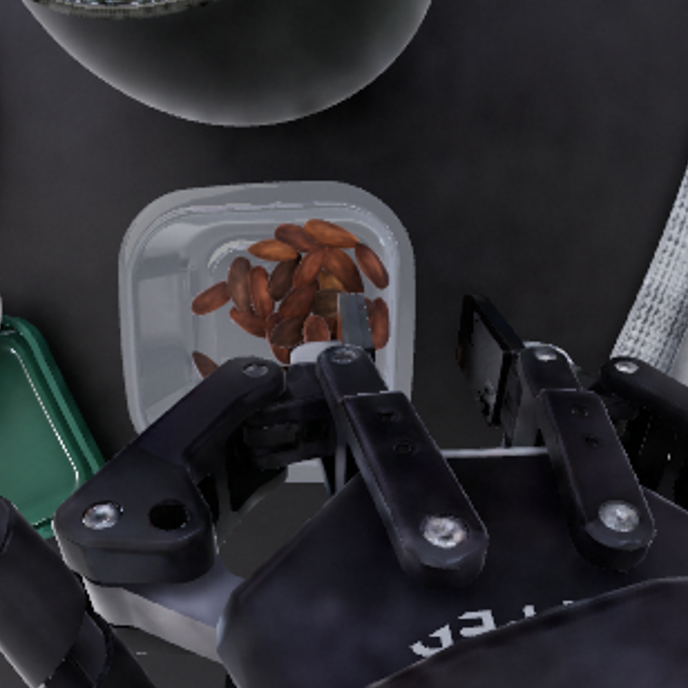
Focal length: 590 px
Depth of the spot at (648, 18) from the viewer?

17.2 centimeters

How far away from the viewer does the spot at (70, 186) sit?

20.0 centimeters

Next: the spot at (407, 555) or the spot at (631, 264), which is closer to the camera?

the spot at (407, 555)

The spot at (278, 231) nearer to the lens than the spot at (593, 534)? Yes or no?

no

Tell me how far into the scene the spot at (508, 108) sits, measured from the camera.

18.4 centimeters

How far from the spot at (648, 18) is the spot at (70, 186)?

22.1 centimeters

